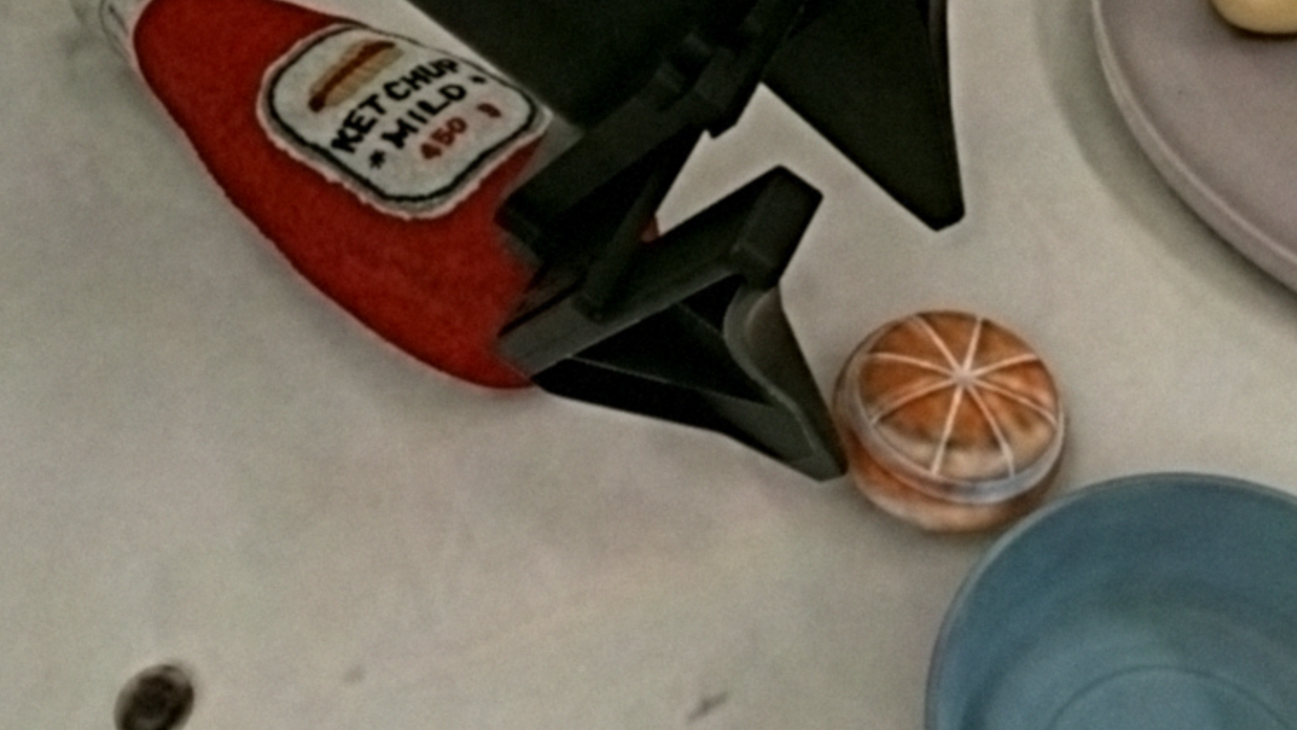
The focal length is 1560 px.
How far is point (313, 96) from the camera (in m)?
0.41
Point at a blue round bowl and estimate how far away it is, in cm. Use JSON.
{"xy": [1143, 672], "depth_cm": 36.4}
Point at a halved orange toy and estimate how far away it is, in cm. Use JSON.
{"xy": [991, 450], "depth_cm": 36.7}
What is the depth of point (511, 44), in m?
0.30
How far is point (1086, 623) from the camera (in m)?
0.37
